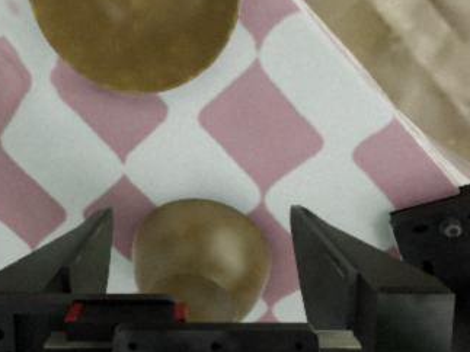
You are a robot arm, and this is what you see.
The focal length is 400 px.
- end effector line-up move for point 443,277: Right 6.8 inches, down 2.7 inches.
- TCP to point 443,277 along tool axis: 3.2 inches.
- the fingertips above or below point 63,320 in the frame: Above.
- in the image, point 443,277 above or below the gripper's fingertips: Below.
